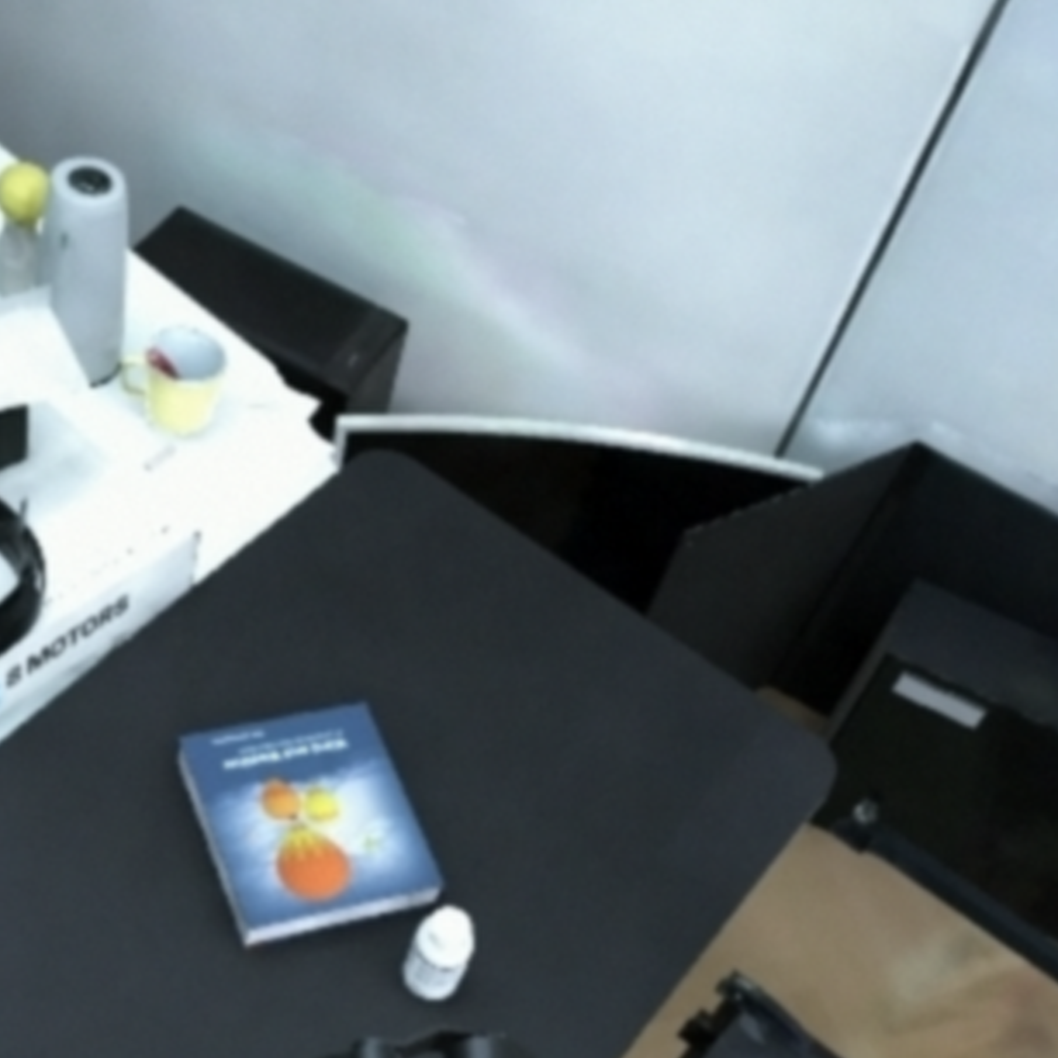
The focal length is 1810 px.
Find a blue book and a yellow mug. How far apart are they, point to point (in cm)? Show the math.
Blue book: at (281, 845), depth ≈ 180.2 cm
Yellow mug: at (178, 347), depth ≈ 217.6 cm
Gap in the image plane ≈ 60.8 cm
Depth gap = 217.6 - 180.2 = 37.4 cm
Total distance = √(gap in the image plane² + depth gap²) = √(60.8² + 37.4²) = 71.4 cm
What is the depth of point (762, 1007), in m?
1.780
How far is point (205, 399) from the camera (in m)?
2.145
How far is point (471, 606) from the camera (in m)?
2.094
